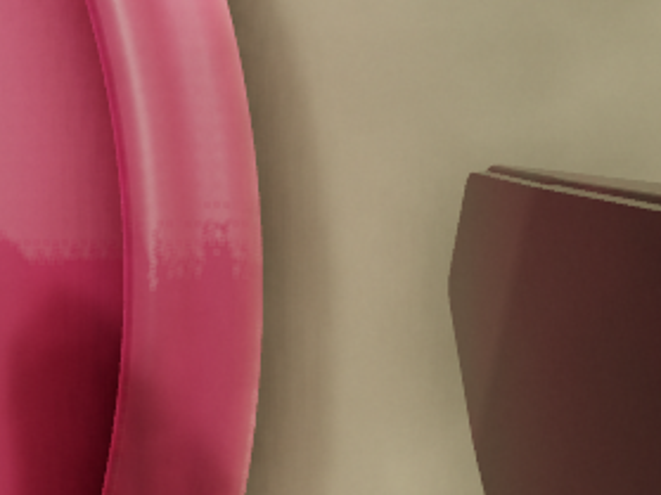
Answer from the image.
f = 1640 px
Query: Can you tell how far the spot at <48, 60> is from the camera (cm)? Round it. Reply in plain English.
Result: 13 centimetres from the camera.
Query: What's the range from the camera to the spot at <456, 285> (cm)? Round it. Reply in plain English.
Result: It's 11 centimetres away.
Query: the spot at <458, 105> further than 7 centimetres from cam
Return a boolean.
Result: true
